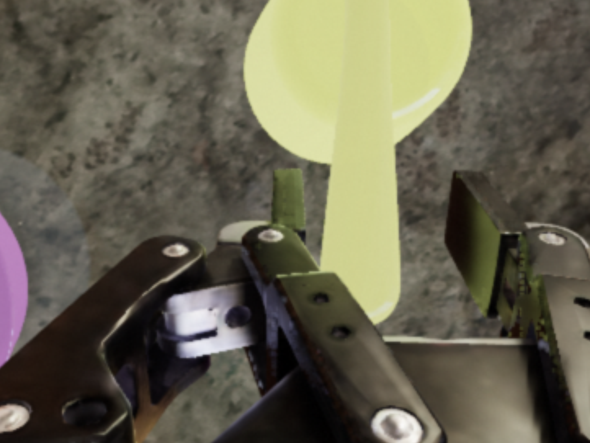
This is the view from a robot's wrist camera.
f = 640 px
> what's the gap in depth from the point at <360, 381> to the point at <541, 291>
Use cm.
2.2 cm
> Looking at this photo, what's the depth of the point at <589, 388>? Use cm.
8.2 cm
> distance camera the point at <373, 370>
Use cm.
8.3 cm
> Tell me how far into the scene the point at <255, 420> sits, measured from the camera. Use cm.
8.4 cm
